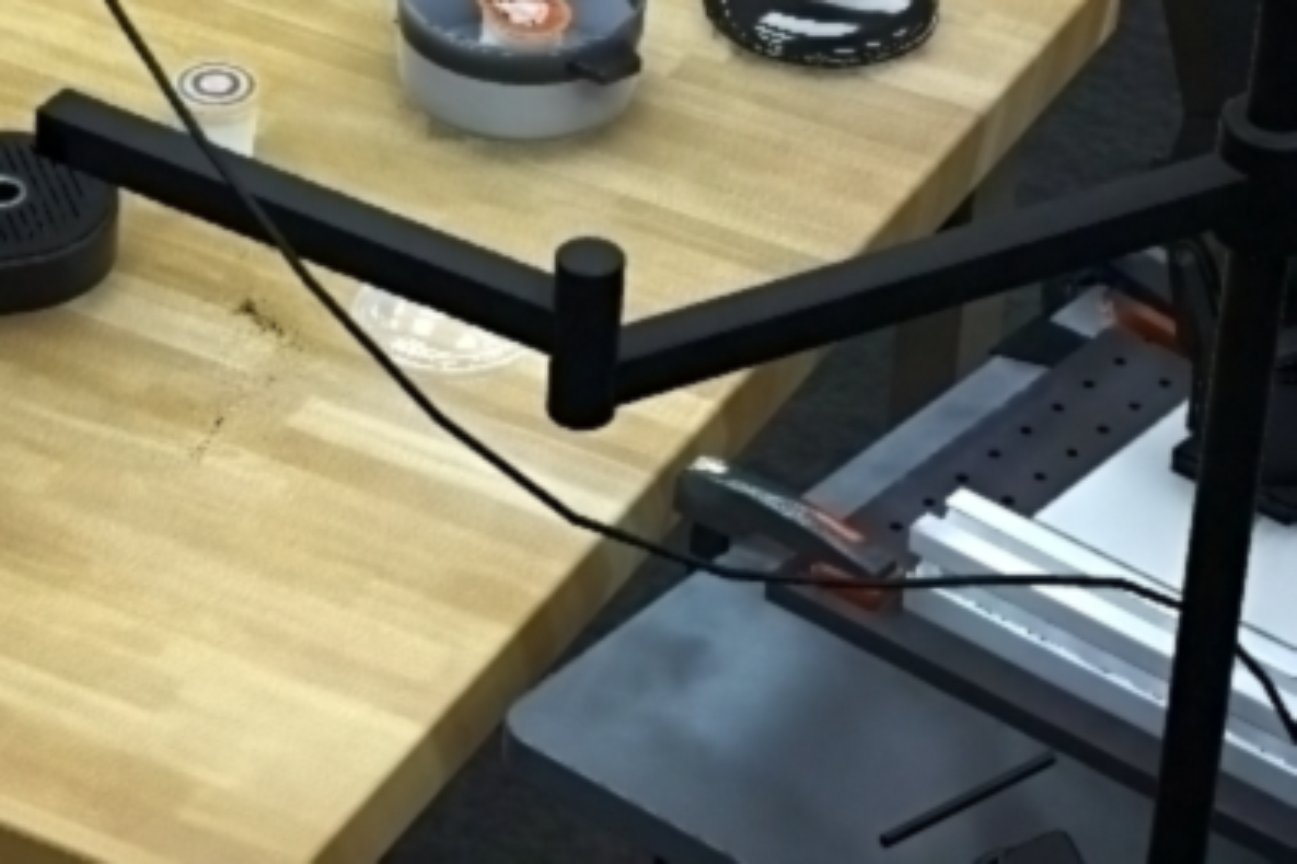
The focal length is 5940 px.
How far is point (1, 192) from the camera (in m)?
2.883
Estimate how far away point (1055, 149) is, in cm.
425.0
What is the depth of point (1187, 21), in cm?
253.2
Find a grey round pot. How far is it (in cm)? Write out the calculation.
Pixel: (435, 34)
Opposite edges: (397, 32), (643, 32)
Size in pixels = 643 - 397 = 246 px
Physical size ~ 12.1 cm
Distance = focal length * physical size / size in pixels = 5940 * 12.1 / 246 = 292.2 cm
